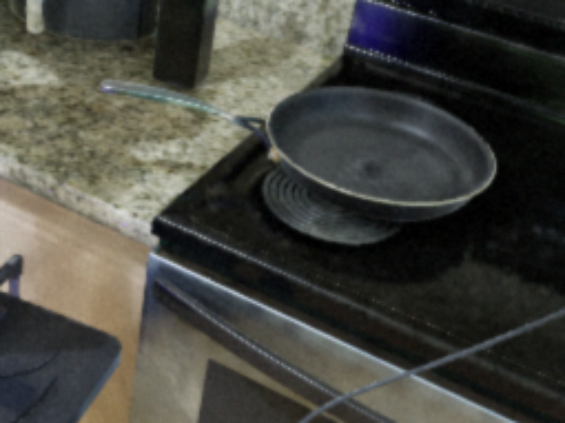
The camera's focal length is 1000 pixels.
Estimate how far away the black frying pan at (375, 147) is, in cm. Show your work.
Actual size: about 48.6 cm
Opposite edges: (99, 84), (489, 181)
Size in pixels = sqrt((489 - 99)^2 + (181 - 84)^2) = 402 px
Distance from the camera = focal length * actual size / size in pixels = 1000 * 48.6 / 402 = 120.9 cm
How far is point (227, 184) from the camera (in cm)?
121.7
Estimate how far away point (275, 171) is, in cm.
122.7
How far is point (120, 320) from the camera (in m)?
1.354
